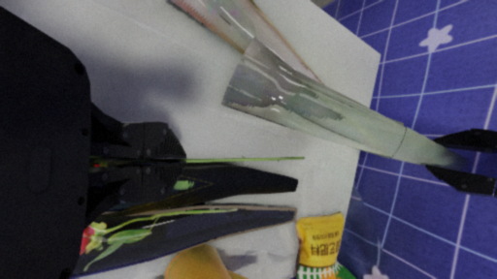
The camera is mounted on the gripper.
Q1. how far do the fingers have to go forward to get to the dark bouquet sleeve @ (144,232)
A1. Around 5.3 cm.

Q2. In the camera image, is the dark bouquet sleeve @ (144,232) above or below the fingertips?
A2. Below.

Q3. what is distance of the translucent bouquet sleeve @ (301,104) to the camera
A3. Around 30.7 cm.

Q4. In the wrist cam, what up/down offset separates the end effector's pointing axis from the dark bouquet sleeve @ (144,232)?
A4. 9.6 cm down.

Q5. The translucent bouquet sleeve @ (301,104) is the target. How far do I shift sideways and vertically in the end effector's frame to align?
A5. 15.9 cm right; 8.7 cm up.

